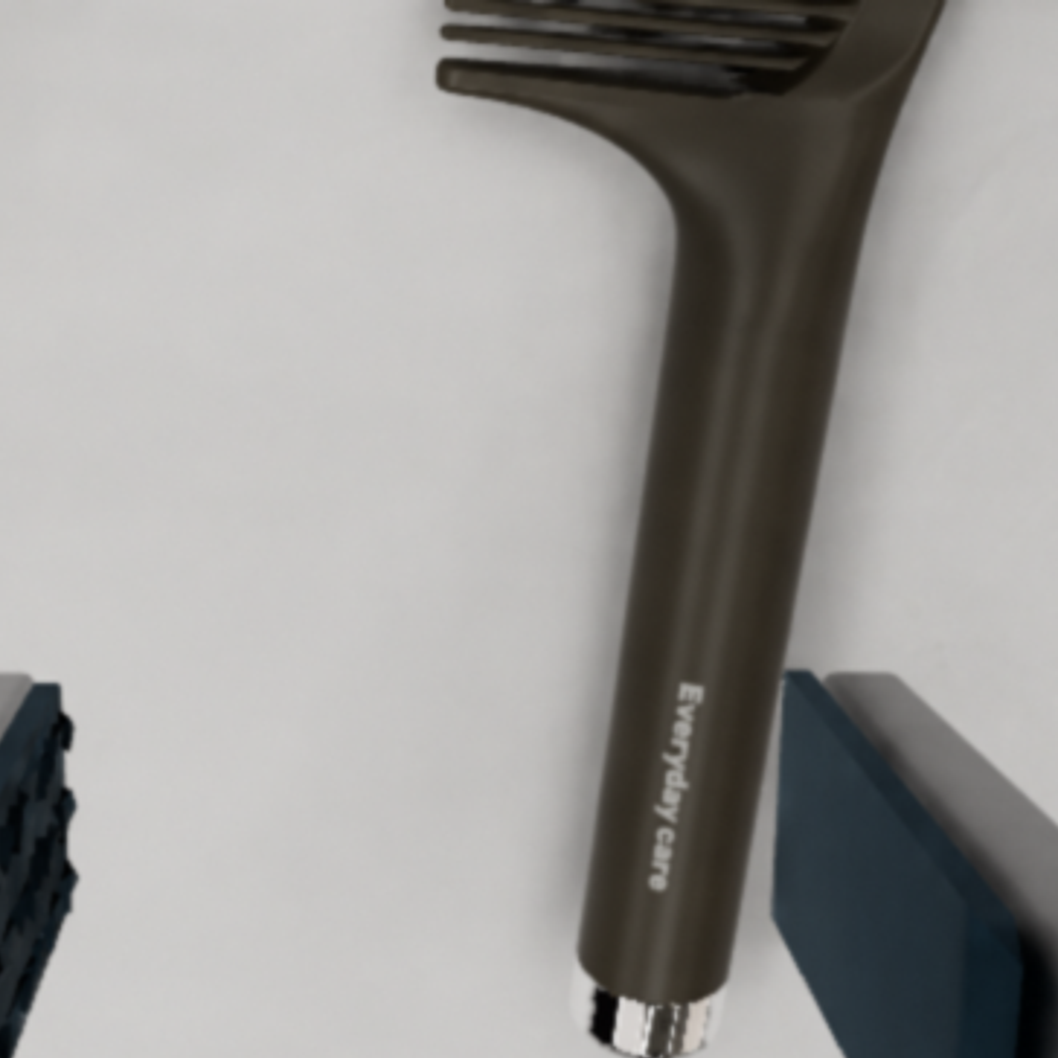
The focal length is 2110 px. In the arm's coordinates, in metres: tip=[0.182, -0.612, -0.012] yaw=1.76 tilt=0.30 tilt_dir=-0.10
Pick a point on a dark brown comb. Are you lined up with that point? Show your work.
Dark brown comb: at (809, 143)
Where the gripper would land: (472, 378)
Error right in the image ≈ 0.032 m
Error up in the image ≈ 0.031 m
Image right, in the arm's axes = (cos(yaw), sin(yaw)) = (cos(1.76), sin(1.76)) = (-0.188, 0.982)
Image up, in the arm's axes = (-sin(yaw), cos(yaw)) = (-0.982, -0.188)
Move = error right × image right + error up × image up = 0.032 × (-0.188, 0.982) + 0.031 × (-0.982, -0.188) = (-0.036, 0.026) m
Target = tip + move = (0.182, -0.612) + (-0.036, 0.026) = (0.146, -0.586) m
Distance to move = √((-0.036)² + 0.026²) = 0.044 m
Lined up (within 0.02 m)? 0.044 ≥ 0.02, so no
